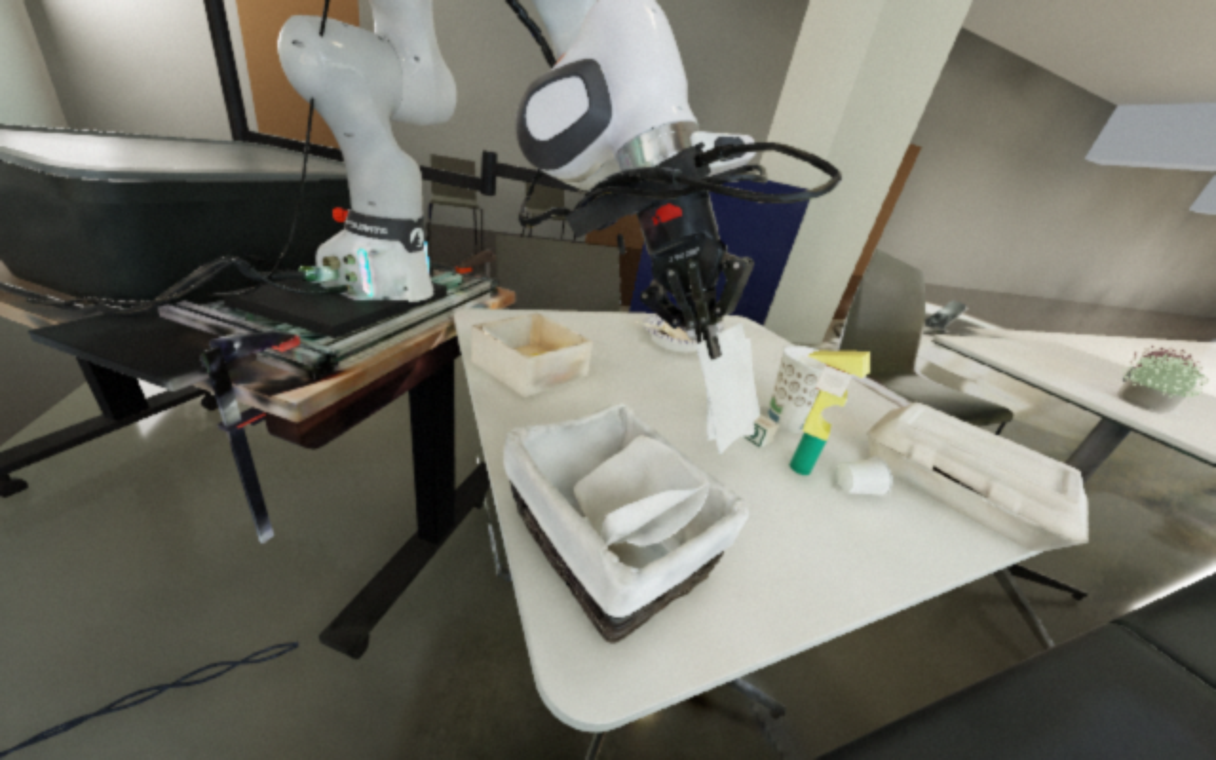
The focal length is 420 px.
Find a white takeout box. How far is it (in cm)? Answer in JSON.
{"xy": [971, 479], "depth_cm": 50.4}
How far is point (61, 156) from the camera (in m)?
0.60
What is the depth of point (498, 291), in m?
1.04
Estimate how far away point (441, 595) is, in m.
1.08
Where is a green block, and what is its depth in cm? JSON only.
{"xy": [812, 453], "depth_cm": 53.4}
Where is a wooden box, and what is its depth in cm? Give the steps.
Location: (563, 356)
Edge pixels: (477, 365), (592, 342)
Size in the image = sqrt((592 - 477)^2 + (365 - 342)^2) = 117 px
Actual size ≈ 18.2 cm
Distance = focal length * actual size / size in the image = 420 * 18.2 / 117 = 65.3 cm
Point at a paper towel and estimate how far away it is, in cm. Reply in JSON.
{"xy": [618, 496], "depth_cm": 37.6}
